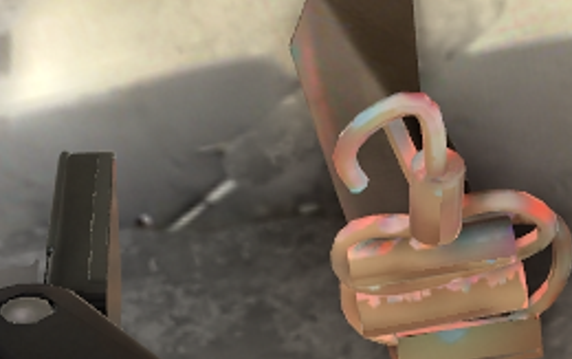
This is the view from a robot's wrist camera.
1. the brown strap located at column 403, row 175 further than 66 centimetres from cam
No
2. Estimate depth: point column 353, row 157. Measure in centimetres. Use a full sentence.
The range from the camera to point column 353, row 157 is 34.7 centimetres.
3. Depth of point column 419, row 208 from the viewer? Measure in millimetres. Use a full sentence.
The camera is separated from point column 419, row 208 by 362 millimetres.
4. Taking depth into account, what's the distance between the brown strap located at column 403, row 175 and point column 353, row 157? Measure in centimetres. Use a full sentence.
Point column 353, row 157 lies at a distance from the brown strap located at column 403, row 175 of about 4.6 centimetres.
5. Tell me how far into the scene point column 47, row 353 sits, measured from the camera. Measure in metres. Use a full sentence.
The z-distance from the camera to point column 47, row 353 is 0.110 metres.
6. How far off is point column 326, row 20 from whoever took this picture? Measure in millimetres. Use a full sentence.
Point column 326, row 20 lies at roughly 362 millimetres from the camera.
